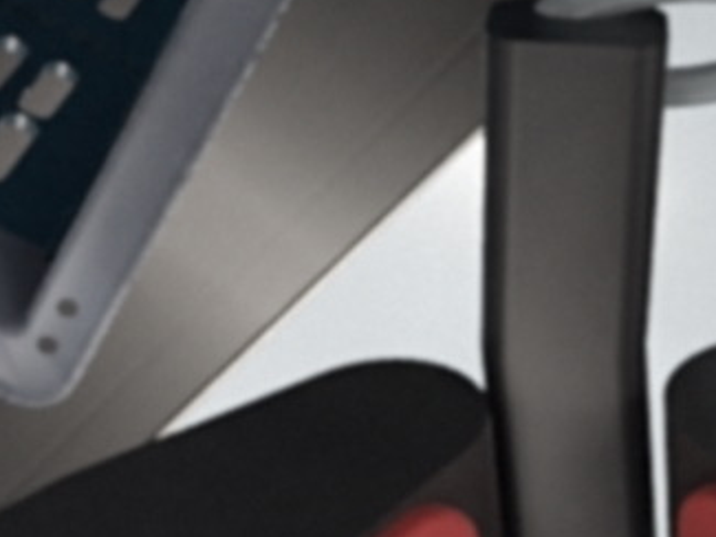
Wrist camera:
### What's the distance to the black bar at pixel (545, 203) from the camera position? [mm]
146 mm

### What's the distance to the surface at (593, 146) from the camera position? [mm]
142 mm

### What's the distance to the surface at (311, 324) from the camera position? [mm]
1187 mm

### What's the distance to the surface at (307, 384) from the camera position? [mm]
166 mm

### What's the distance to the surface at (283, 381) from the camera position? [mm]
1218 mm

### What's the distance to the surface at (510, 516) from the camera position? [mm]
166 mm

